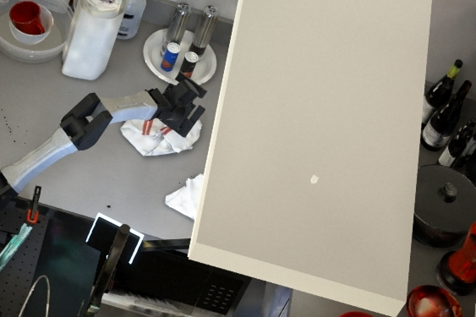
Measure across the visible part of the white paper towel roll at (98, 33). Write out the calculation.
Real size ≈ 13.6 cm
Opposite edges: (70, 25), (115, 39)
Size in the image = √((115 - 70)² + (39 - 25)²) = 47 px
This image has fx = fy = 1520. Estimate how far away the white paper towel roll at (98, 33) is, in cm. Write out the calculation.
Depth = focal length · real size / size in the image = 1520 · 13.6 / 47 = 439.8 cm
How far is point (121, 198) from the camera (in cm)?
428.1
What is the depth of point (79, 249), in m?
4.097
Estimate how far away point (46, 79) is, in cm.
446.2
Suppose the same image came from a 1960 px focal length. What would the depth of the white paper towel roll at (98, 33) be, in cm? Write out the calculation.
Depth = focal length · real size / size in the image = 1960 · 13.6 / 47 = 567.1 cm
